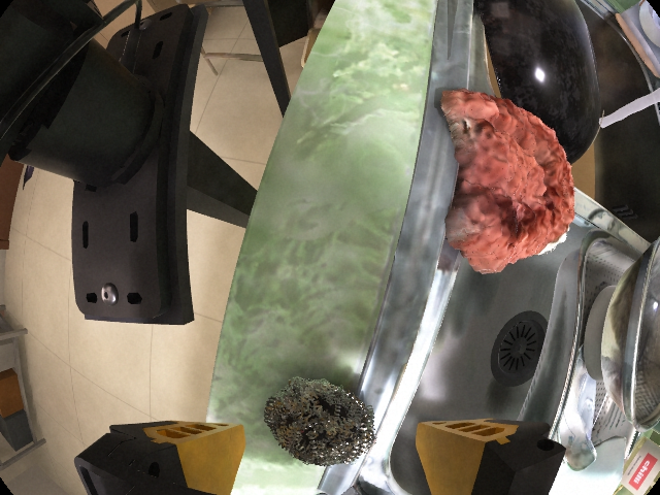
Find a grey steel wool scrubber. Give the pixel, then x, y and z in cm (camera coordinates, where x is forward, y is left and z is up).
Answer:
[316, 434], at (10.3, 0.6, -8.2)

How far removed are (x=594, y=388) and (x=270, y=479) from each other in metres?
0.331

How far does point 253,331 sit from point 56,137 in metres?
0.131

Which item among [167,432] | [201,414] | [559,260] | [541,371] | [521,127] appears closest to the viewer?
[167,432]

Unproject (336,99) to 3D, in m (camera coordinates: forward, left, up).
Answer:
(0.143, -0.004, 0.085)

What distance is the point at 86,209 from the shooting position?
0.367 feet

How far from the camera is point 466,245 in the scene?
0.135 m

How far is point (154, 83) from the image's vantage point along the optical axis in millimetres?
114

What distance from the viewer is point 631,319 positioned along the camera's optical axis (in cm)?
11.4

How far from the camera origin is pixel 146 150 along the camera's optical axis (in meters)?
0.109

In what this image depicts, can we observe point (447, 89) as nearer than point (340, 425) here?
No

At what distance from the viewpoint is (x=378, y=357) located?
0.138m

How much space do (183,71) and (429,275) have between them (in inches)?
7.13

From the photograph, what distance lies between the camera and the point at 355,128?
5.61 inches

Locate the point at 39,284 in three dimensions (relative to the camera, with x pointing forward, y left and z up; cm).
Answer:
(94.9, 166.4, -21.0)

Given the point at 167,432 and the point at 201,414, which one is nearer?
the point at 167,432

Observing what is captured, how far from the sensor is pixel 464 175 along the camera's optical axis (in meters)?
0.132

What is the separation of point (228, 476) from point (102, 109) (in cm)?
16.0
